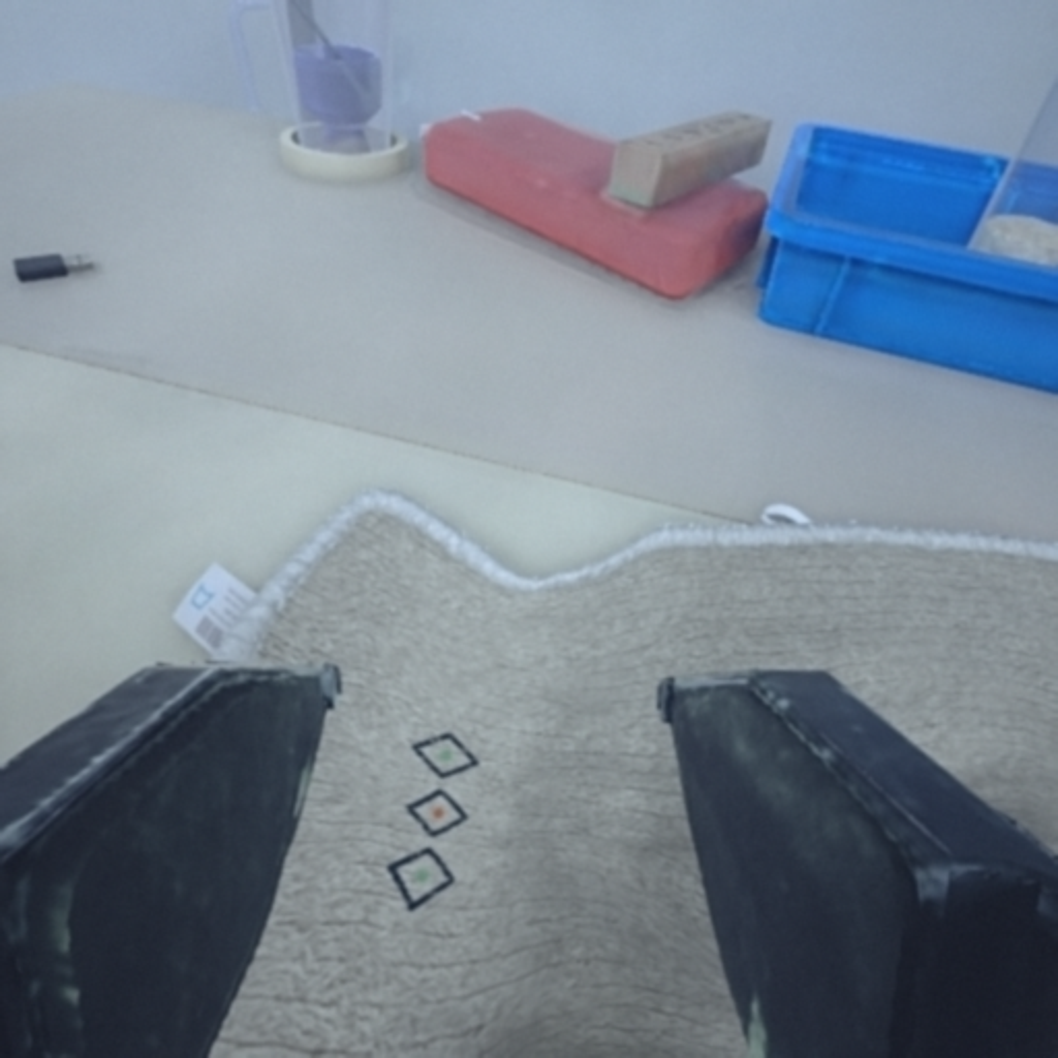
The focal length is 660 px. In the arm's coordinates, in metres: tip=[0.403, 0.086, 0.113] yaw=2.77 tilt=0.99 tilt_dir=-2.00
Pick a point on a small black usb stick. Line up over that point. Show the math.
Small black usb stick: pixel (50, 263)
Spot straight below the gripper: (476, 916)
Error right in the picture ≈ -0.245 m
Error up in the picture ≈ 0.306 m
Picture right, in the arm's axes = (cos(yaw), sin(yaw)) = (cos(2.77), sin(2.77)) = (-0.932, 0.363)
Picture up, in the arm's axes = (-sin(yaw), cos(yaw)) = (-0.363, -0.932)
Move = error right × picture right + error up × picture up = -0.245 × (-0.932, 0.363) + 0.306 × (-0.363, -0.932) = (0.117, -0.374) m
Goal = tip + move = (0.403, 0.086) + (0.117, -0.374) = (0.520, -0.288) m
Length of the move = √(0.117² + (-0.374)²) = 0.392 m
Lined up already (within 0.02 m)? 0.392 ≥ 0.02, so no
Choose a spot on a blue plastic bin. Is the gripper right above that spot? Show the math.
Blue plastic bin: pixel (885, 242)
Spot straight below the gripper: (476, 916)
Error right in the picture ≈ 0.185 m
Error up in the picture ≈ 0.290 m
Picture right, in the arm's axes = (cos(yaw), sin(yaw)) = (cos(2.77), sin(2.77)) = (-0.932, 0.363)
Picture up, in the arm's axes = (-sin(yaw), cos(yaw)) = (-0.363, -0.932)
Move = error right × picture right + error up × picture up = 0.185 × (-0.932, 0.363) + 0.290 × (-0.363, -0.932) = (-0.278, -0.203) m
Goal = tip + move = (0.403, 0.086) + (-0.278, -0.203) = (0.125, -0.117) m
Length of the move = √((-0.278)² + (-0.203)²) = 0.344 m
Lined up (within 0.02 m)? 0.344 ≥ 0.02, so no
